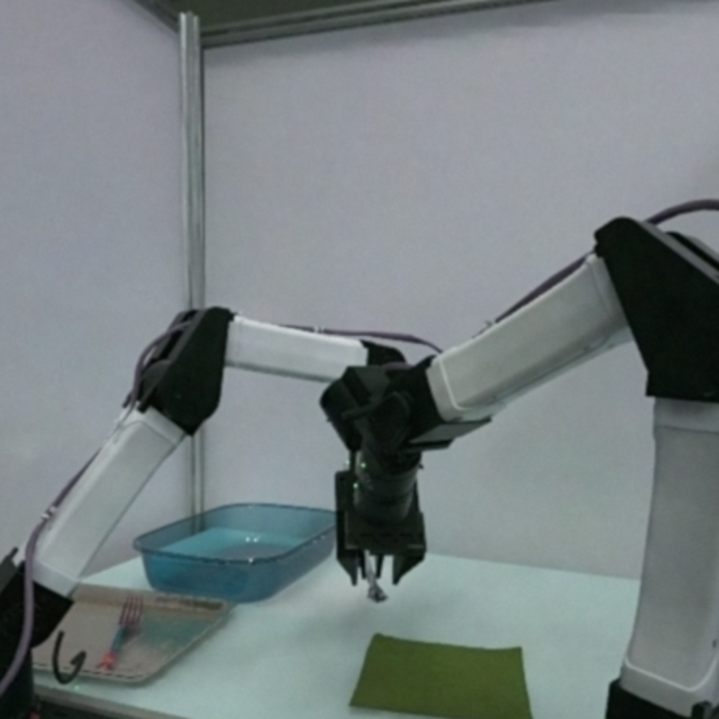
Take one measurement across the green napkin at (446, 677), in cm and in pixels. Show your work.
Real size ≈ 19.5 cm
Endpoints: (362, 666), (526, 689)
Size in the image = √((526 - 362)² + (689 - 666)²) = 166 px
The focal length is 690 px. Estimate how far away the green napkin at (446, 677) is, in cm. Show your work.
Depth = focal length × real size / size in the image = 690 × 19.5 / 166 = 81.1 cm
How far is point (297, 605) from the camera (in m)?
1.04
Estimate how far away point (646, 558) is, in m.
0.45
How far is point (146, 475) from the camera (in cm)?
69.7
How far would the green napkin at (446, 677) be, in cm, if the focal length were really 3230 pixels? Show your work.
Depth = focal length × real size / size in the image = 3230 × 19.5 / 166 = 379.4 cm
